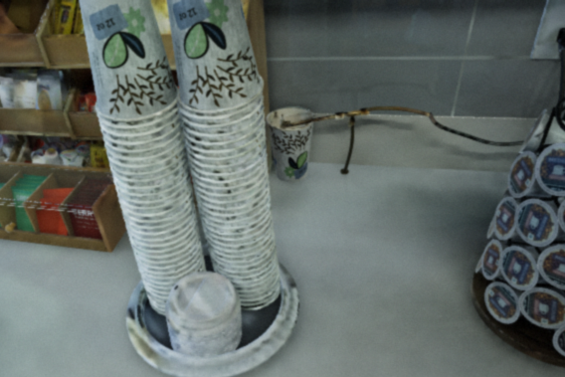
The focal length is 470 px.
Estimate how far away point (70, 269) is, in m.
0.772
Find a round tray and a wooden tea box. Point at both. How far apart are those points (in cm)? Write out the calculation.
Round tray: pixel (256, 329), depth ≈ 62.4 cm
Wooden tea box: pixel (11, 214), depth ≈ 79.8 cm
Gap across the image ≈ 43.1 cm
Depth gap = 79.8 − 62.4 = 17.4 cm
Straight-line distance = √(gap across the image² + depth gap²) = √(43.1² + 17.4²) = 46.5 cm
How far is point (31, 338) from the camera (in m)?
0.667
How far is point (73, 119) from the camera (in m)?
0.815
